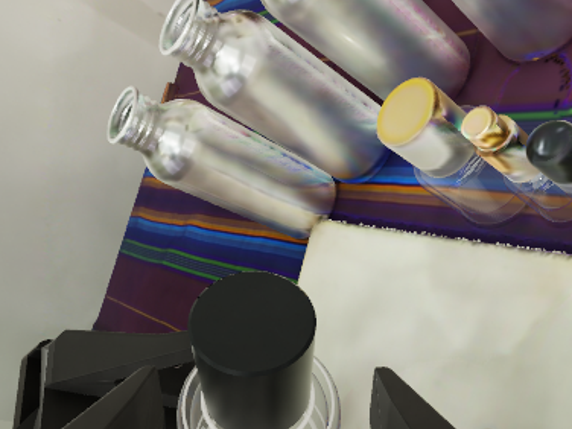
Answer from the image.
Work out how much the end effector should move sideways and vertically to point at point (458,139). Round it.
right: 8 cm, up: 1 cm

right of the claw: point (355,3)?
yes

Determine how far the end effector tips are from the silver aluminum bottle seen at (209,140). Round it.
roughly 24 cm

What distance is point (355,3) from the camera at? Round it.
roughly 27 cm

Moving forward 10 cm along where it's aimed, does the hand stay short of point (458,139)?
yes

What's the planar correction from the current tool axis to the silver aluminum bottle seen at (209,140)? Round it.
left: 4 cm, down: 2 cm

